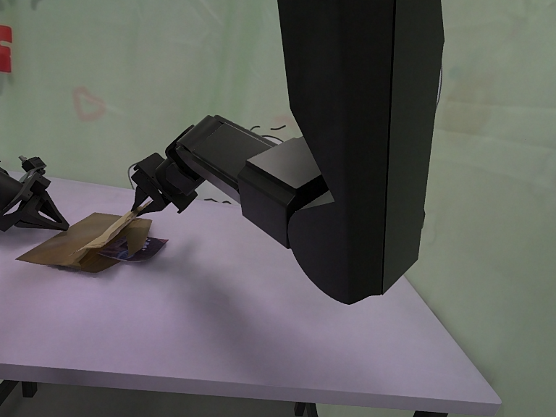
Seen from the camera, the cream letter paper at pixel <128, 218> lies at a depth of 57 centimetres.
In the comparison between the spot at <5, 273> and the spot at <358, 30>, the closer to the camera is the spot at <358, 30>.
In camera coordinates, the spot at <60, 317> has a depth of 44 centimetres.
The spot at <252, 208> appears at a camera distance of 36 centimetres.
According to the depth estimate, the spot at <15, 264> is 52 centimetres from the camera.
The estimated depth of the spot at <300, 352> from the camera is 46 centimetres.
